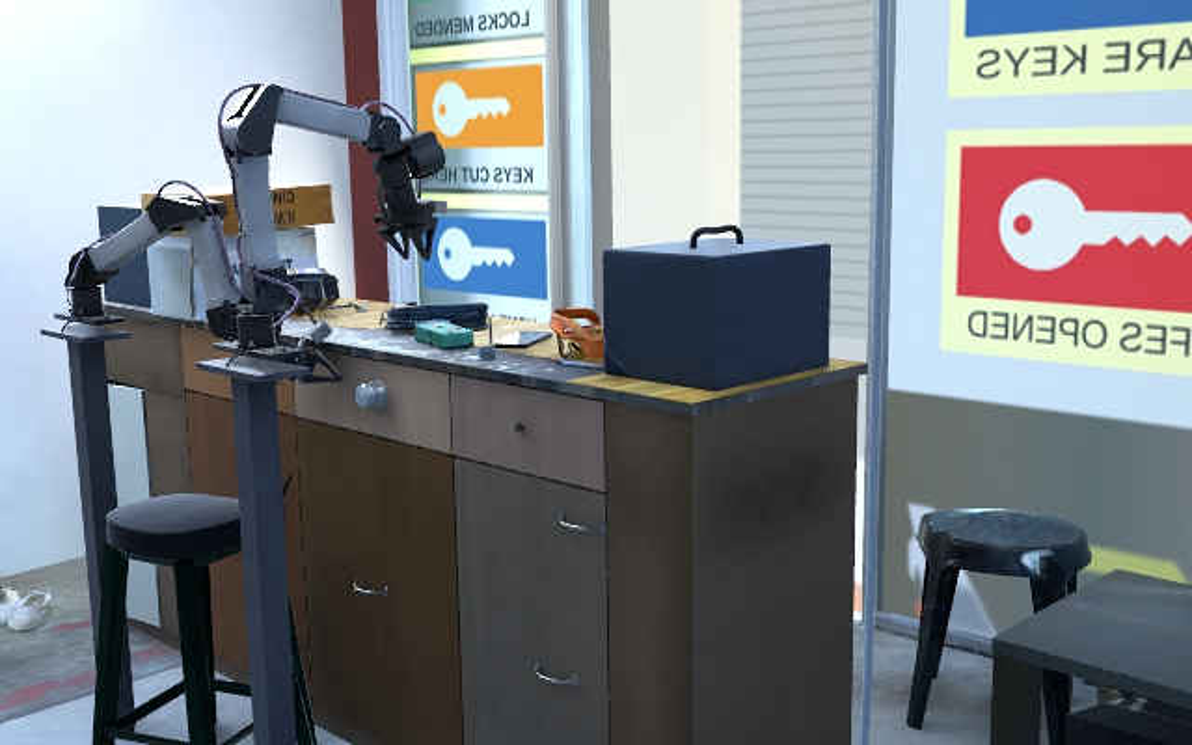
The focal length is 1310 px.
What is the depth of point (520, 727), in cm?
240.9
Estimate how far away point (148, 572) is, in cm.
341.9
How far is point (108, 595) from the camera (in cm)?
264.0
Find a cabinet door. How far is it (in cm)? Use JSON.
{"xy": [516, 528], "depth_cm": 233.9}
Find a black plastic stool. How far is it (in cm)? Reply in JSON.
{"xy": [1051, 578], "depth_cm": 272.5}
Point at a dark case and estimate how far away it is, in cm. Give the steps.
Location: (779, 315)
Endpoints: (603, 308), (830, 308)
Apparent span = 830 - 603 = 227 px
True span ≈ 39.1 cm
Depth = focal length * true span / apparent span = 1310 * 39.1 / 227 = 225.6 cm
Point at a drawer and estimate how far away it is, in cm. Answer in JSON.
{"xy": [557, 423], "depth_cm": 222.2}
